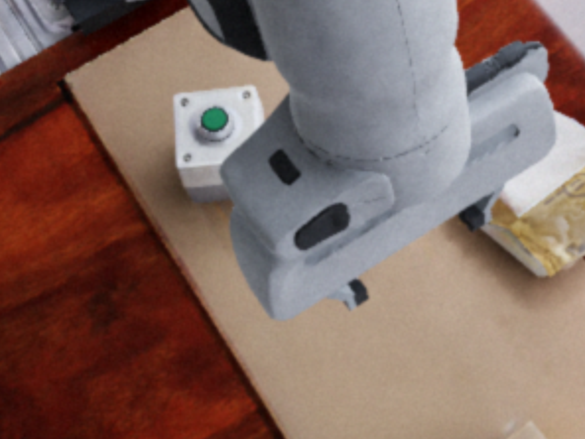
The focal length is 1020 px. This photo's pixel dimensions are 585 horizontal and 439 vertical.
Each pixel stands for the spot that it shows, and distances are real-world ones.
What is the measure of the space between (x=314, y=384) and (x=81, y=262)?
0.236 metres

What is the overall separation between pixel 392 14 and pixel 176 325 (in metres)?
0.514

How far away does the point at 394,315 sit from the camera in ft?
2.786

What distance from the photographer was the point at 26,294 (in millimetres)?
898

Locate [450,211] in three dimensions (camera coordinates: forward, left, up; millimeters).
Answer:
(590, -92, 5)

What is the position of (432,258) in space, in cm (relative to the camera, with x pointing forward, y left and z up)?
(86.5, -11.9, -3.4)

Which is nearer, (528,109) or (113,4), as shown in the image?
(528,109)

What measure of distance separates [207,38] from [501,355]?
403mm

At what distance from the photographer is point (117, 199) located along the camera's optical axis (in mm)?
925

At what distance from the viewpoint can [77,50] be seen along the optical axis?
0.989 metres

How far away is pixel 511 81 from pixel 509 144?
3.9 centimetres

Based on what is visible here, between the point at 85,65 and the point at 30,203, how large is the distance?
0.142m

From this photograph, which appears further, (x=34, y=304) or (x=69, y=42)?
(x=69, y=42)

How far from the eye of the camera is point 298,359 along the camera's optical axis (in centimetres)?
84.3

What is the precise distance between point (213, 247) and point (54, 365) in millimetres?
167

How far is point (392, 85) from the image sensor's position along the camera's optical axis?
441 millimetres

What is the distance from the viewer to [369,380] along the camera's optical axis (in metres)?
0.830

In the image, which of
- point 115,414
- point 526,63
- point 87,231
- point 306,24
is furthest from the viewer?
point 87,231

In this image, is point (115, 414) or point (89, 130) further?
point (89, 130)

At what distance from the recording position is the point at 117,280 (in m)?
0.895

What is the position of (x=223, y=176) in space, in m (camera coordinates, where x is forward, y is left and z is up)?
(0.532, 0.036, 0.022)

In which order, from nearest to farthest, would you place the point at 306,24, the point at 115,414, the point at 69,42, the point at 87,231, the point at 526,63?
1. the point at 306,24
2. the point at 526,63
3. the point at 115,414
4. the point at 87,231
5. the point at 69,42

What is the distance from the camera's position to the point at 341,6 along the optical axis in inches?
15.89
